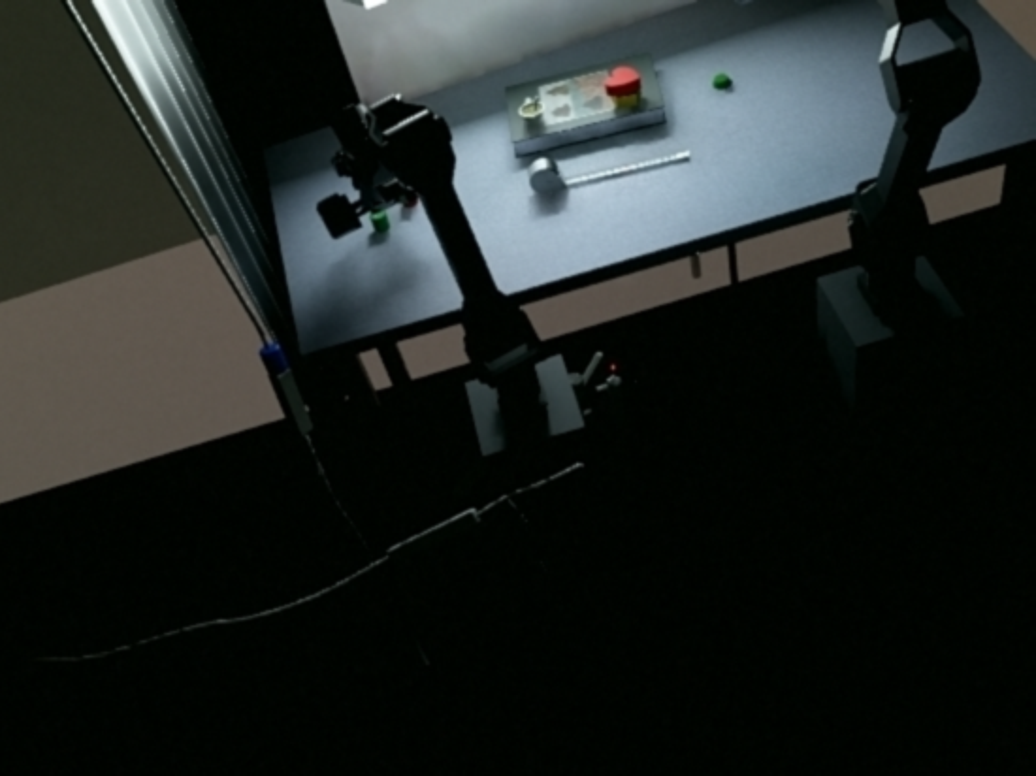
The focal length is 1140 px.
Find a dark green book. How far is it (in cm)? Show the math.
Pixel: (590, 115)
Opposite edges: (508, 124), (659, 86)
Size in the image = √((659 - 508)² + (124 - 86)²) = 156 px
True size ≈ 25.1 cm
Distance = focal length × true size / size in the image = 1140 × 25.1 / 156 = 183.4 cm
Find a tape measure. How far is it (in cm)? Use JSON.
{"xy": [543, 183], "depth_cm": 180.1}
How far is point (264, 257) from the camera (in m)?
1.868
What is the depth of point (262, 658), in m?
2.318
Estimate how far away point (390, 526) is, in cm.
244.5
